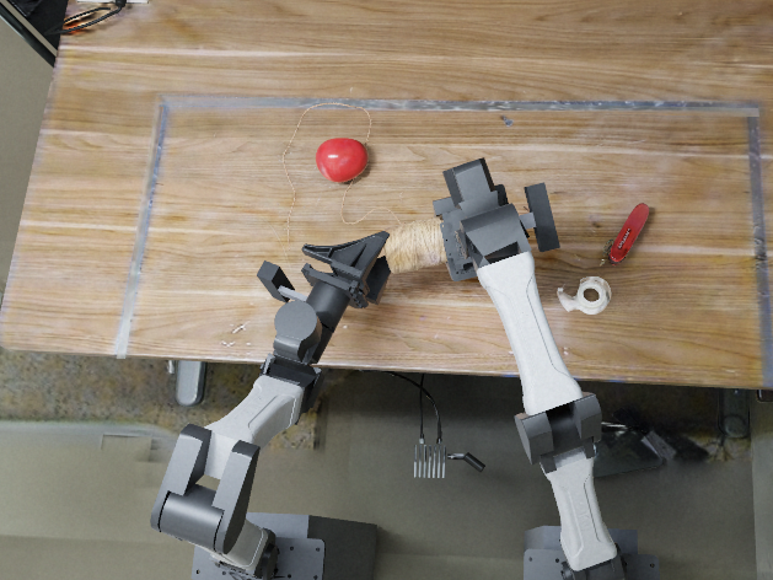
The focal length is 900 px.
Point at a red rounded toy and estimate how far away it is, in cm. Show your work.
Location: (348, 159)
Edges: (315, 160), (368, 160)
Size in the image = 368 - 315 = 53 px
Real size ~ 8.8 cm
Distance = focal length * real size / size in the image = 900 * 8.8 / 53 = 149.4 cm
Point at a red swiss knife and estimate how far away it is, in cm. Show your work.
Location: (622, 239)
Edges: (608, 259), (648, 209)
Size in the image = sqrt((648 - 608)**2 + (259 - 209)**2) = 64 px
Real size ~ 10.8 cm
Distance = focal length * real size / size in the image = 900 * 10.8 / 64 = 151.9 cm
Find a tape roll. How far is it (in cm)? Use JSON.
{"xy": [585, 305], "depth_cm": 145.1}
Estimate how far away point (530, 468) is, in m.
2.242
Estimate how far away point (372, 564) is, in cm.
216.3
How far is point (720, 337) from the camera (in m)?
1.443
